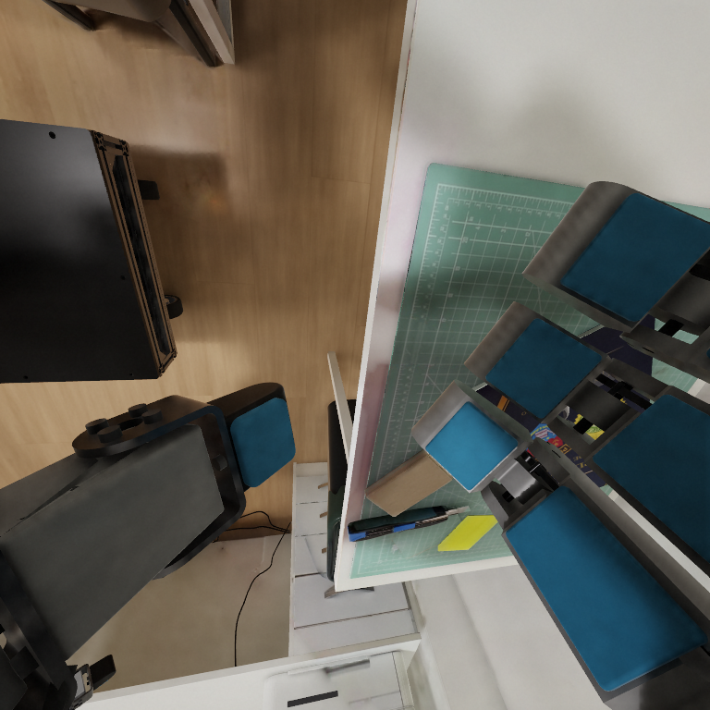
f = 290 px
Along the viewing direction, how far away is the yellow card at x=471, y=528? 49.1 cm
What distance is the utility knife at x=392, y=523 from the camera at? 42.4 cm
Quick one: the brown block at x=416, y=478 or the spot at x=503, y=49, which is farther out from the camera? The brown block at x=416, y=478
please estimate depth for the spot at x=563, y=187 25.5 cm
